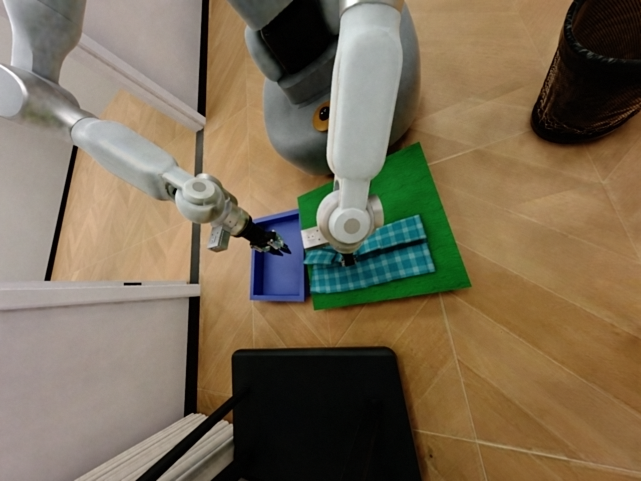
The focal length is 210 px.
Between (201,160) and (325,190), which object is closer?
(325,190)

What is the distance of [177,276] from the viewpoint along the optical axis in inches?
54.19

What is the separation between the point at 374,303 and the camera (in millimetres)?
721

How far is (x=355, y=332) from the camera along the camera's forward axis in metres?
0.74

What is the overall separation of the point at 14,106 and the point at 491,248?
1.07 metres

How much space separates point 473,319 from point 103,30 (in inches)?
84.06

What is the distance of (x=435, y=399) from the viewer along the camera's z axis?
0.59 metres

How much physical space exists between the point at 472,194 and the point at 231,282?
1.12m

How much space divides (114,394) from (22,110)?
1.04 metres

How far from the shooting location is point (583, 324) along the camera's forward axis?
48.2 centimetres

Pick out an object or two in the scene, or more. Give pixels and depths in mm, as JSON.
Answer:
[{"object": "black stand", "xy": [305, 424], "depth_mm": 682}, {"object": "board", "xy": [396, 194], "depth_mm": 655}]

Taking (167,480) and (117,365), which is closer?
(167,480)

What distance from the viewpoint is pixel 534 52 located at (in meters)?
0.61

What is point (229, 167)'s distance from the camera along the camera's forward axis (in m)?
1.29

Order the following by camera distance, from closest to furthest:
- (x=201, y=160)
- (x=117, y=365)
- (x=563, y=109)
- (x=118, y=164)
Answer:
1. (x=118, y=164)
2. (x=563, y=109)
3. (x=117, y=365)
4. (x=201, y=160)

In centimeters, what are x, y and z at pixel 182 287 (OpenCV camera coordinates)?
(-76.5, 26.2, 114.1)

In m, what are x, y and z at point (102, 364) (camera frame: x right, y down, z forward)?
(-0.885, 0.501, 0.835)

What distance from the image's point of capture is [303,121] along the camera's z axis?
0.66m
